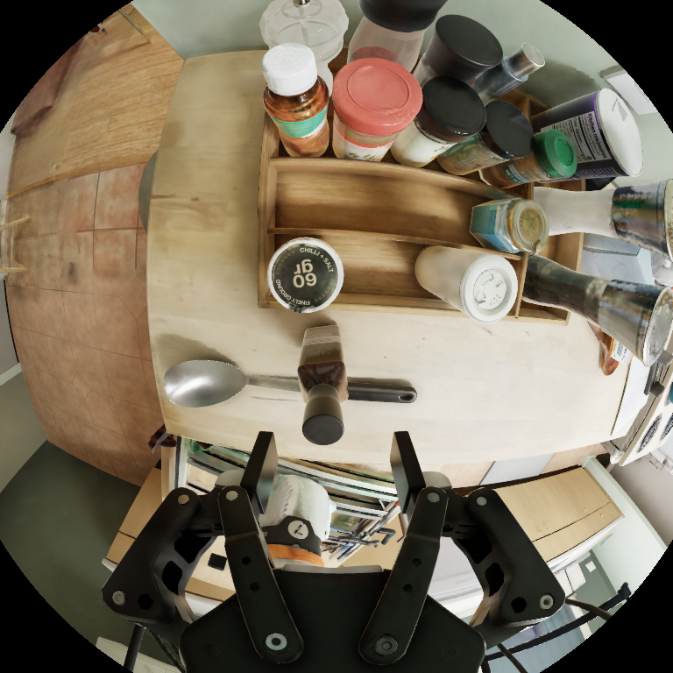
### Tell me how the hand must move, in its own frame, to be at the white shaker can at pixel <486, 301>. Reply in plain English.
0.107 meters right, 0.062 meters up and 0.061 meters forward in the gripper frame.

### How far away does the black handled spoon at pixel <201, 389> sit from the point where this was shot? Tell me briefly.
About 0.303 meters.

### Needed: the hand-frame displacement taking the fingertips to the spot at <383, 117>. Answer in a sentence.
That's 0.028 meters right, 0.174 meters up and 0.048 meters forward.

